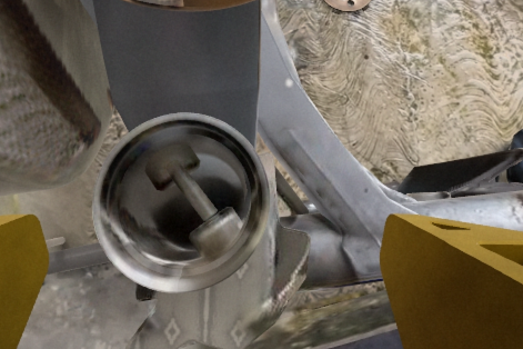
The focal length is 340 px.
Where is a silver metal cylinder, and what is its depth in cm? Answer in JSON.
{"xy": [169, 196], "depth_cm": 17.5}
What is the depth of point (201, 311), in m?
0.174
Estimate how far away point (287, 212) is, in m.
0.265
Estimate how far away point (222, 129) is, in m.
0.110
